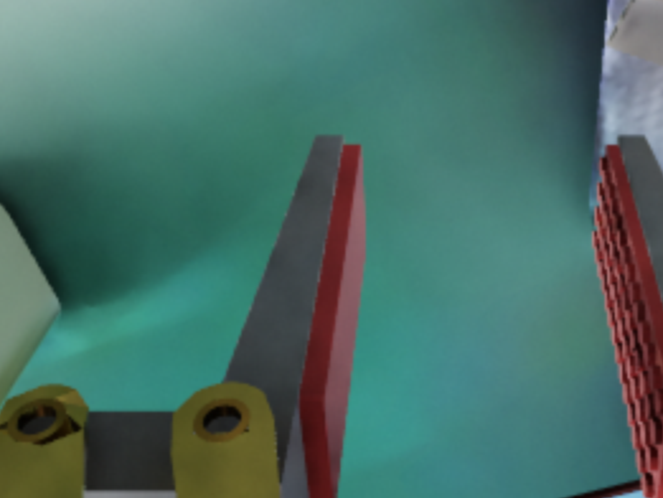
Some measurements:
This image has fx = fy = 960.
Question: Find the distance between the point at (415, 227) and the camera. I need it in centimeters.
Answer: 30 cm

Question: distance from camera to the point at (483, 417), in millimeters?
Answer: 343 mm

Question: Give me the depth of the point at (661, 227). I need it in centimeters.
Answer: 13 cm

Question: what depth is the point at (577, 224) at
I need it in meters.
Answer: 0.28 m

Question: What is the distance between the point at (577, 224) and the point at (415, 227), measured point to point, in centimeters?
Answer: 5 cm

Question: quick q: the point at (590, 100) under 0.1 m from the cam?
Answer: Nope

